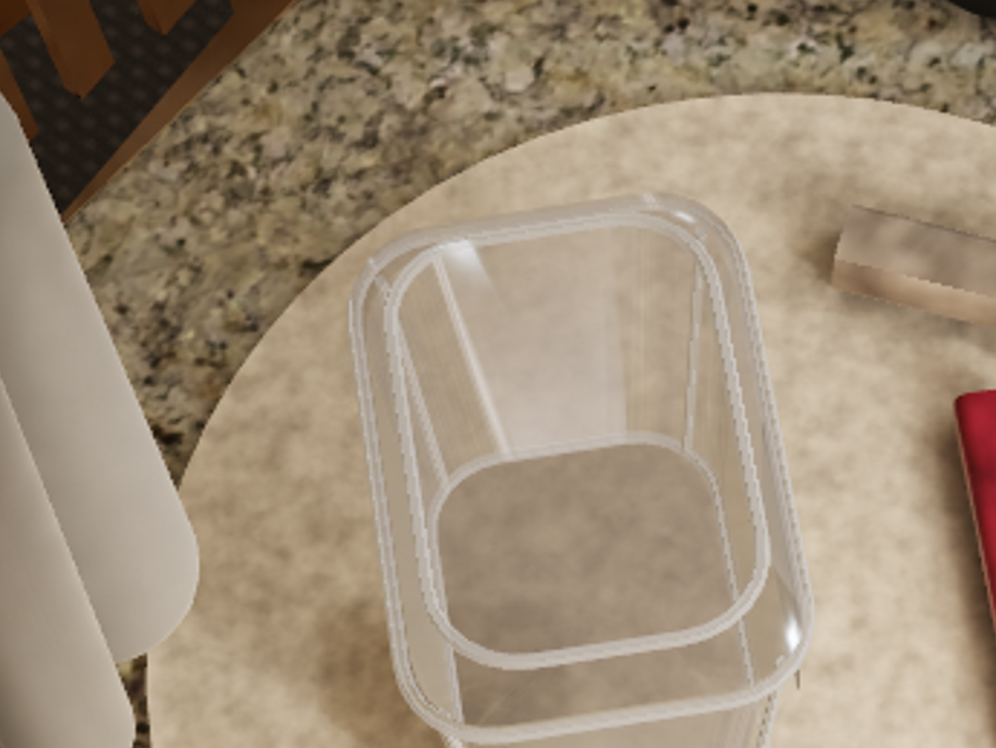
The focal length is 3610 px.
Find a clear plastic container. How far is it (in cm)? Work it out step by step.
Pixel: (549, 345)
Edges: (378, 554), (793, 491)
Apparent size = sqrt((793 - 378)^2 + (554 - 491)^2) = 420 px
True size: about 11.3 cm
Depth = focal length * true size / apparent size = 3610 * 11.3 / 420 = 97.1 cm
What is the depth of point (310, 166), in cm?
118.2
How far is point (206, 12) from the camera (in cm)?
234.3
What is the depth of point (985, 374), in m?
1.129
